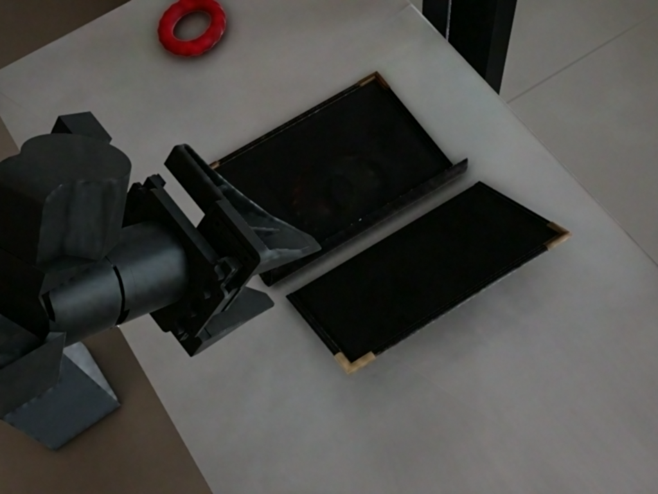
depth from camera for the red ring at (179, 6)
Measure in metres. Answer in JSON.
=> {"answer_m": 0.918}
I'm wondering how far the red ring at (179, 6) is from the point at (373, 21). Measure in metres. Answer in JSON.
=> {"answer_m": 0.217}
How far from the camera would you say the point at (193, 35) is, in metres? Answer in JSON.
=> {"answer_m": 0.920}
Which is closer to the camera if you compare the point at (254, 114) and the point at (462, 435)? Answer in JSON.
=> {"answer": "point at (462, 435)"}
Is the point at (373, 21) nearer to the camera than the point at (49, 7), or the other way round? Answer in JSON.
=> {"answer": "point at (373, 21)"}
Say how far the point at (254, 114) is from the point at (258, 45). Measure in metres. Answer in JSON.
=> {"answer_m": 0.092}
How far off is the point at (258, 45) from whoever took this picture, in metres? Answer in JSON.
=> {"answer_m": 0.907}
